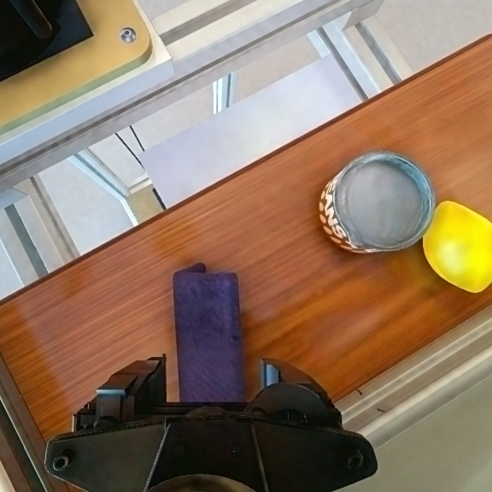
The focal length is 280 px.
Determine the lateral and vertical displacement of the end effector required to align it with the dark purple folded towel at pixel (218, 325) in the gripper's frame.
right 0.1 cm, up 2.6 cm

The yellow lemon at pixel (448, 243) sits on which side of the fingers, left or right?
right

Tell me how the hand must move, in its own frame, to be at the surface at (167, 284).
left 3.6 cm, up 5.0 cm, forward 4.9 cm

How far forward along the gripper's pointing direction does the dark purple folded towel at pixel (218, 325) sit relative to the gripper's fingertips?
1.3 cm

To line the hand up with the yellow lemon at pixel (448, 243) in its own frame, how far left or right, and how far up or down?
right 14.7 cm, up 7.6 cm

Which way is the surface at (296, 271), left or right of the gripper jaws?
right

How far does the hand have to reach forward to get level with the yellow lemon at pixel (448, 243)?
1.8 cm

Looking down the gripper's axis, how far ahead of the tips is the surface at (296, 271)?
5.0 cm

